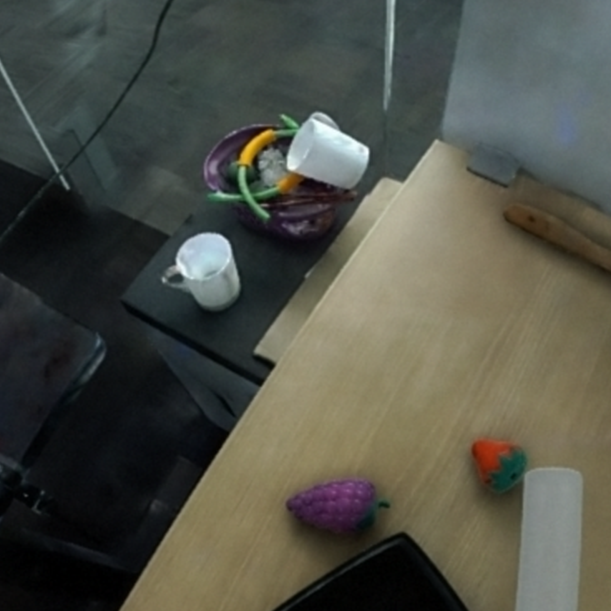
Input: From the camera, how far is the white squeeze bottle at (542, 548)?
Output: around 389 millimetres
Input: What's the camera depth reading for the strawberry toy at (497, 470)?
Output: around 432 millimetres
Input: Between pixel (329, 414) and pixel (210, 322), which is at greater depth?
Output: pixel (210, 322)
